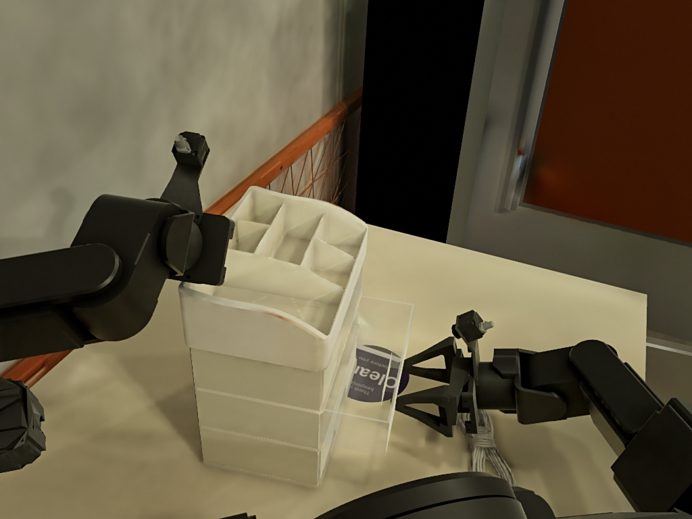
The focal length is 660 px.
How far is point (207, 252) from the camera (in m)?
0.617
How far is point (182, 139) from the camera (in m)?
0.603
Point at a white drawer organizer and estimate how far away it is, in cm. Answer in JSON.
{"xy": [283, 407], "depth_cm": 72.3}
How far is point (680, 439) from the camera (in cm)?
56.9
